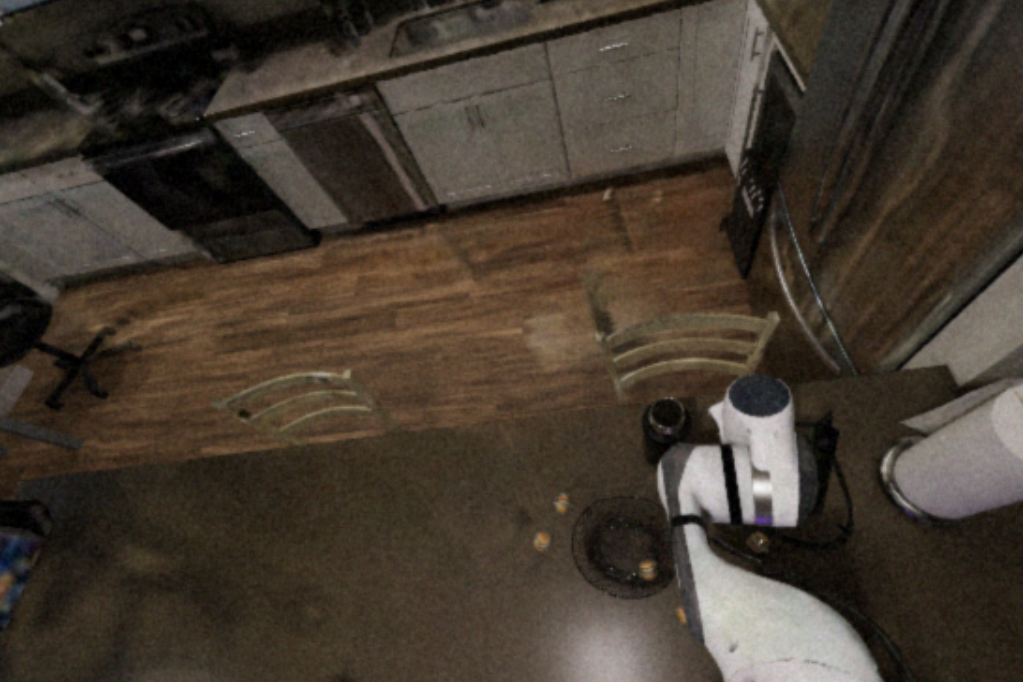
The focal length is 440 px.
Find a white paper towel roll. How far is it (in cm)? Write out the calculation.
Position in the image: (988, 429)
Opposite edges: (991, 384), (1022, 499)
Span in the image = sqrt((1022 - 991)^2 + (499 - 384)^2) = 119 px
True span: about 16.9 cm
Depth = focal length * true span / span in the image = 440 * 16.9 / 119 = 62.5 cm
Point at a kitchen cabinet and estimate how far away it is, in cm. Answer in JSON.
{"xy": [759, 29], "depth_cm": 180.2}
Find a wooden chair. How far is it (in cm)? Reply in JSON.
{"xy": [373, 409], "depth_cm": 133.1}
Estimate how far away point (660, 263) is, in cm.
236.7
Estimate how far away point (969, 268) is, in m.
0.791
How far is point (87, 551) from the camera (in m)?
1.141
